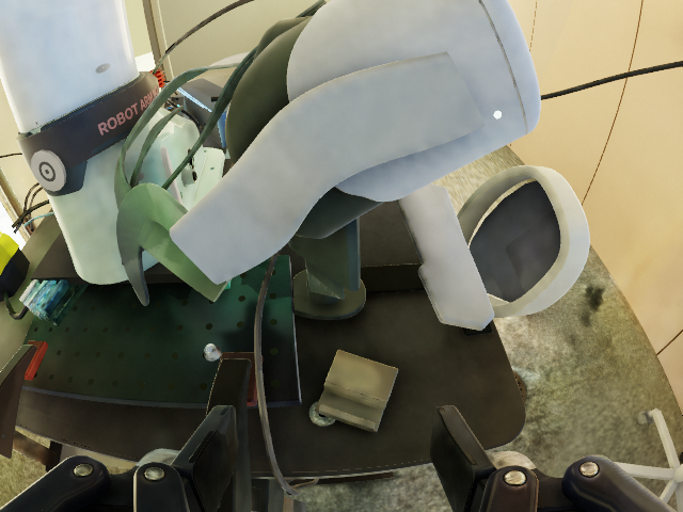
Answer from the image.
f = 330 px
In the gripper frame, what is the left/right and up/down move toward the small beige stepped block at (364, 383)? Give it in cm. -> Move the gripper 1.7 cm to the right and 2.7 cm down.
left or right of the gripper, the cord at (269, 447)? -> Pretty sure it's left.
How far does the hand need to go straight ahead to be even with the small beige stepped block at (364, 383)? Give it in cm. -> Around 9.3 cm forward.
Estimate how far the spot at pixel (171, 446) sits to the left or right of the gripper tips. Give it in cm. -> Best guess: 11.6 cm to the left.
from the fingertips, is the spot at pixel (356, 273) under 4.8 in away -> Yes
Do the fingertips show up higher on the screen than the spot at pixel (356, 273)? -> No.
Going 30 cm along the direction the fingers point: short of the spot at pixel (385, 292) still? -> No
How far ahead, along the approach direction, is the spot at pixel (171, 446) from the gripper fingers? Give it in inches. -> The spot at pixel (171, 446) is 2.7 in ahead.
